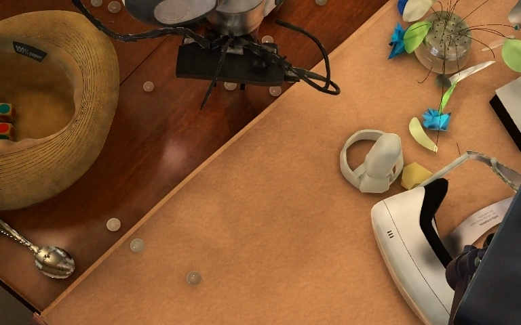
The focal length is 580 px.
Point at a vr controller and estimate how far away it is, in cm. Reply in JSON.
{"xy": [382, 154], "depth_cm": 75.0}
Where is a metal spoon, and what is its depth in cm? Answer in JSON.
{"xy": [60, 268], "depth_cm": 78.1}
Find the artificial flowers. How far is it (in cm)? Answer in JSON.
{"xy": [435, 51], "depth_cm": 90.4}
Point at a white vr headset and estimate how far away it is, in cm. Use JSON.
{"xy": [399, 248], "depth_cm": 73.0}
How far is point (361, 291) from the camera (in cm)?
79.6
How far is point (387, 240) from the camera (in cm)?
73.7
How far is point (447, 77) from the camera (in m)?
0.90
